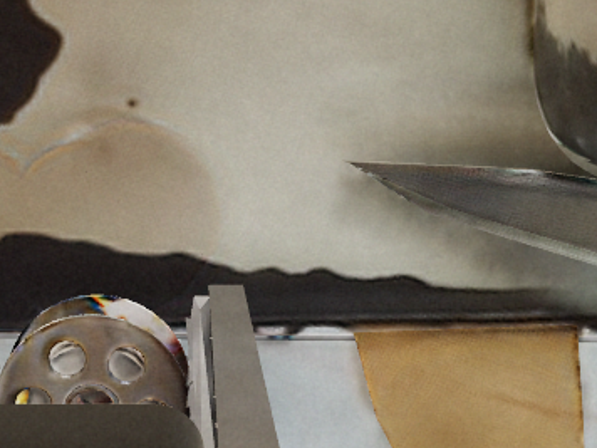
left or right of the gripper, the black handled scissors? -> right
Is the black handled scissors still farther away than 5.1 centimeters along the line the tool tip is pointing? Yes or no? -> no
